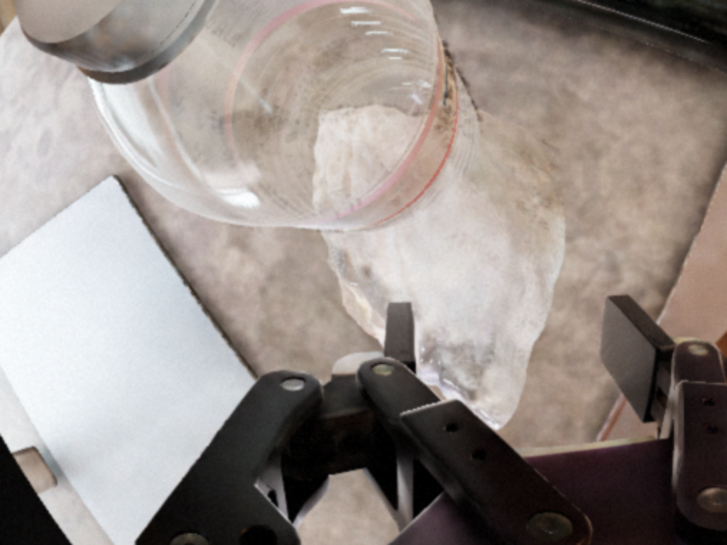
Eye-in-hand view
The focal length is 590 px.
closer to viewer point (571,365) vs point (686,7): Point (686,7).
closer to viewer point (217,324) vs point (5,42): Point (217,324).
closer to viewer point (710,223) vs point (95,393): Point (710,223).
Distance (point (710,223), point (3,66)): 40 cm.
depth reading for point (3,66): 31 cm.
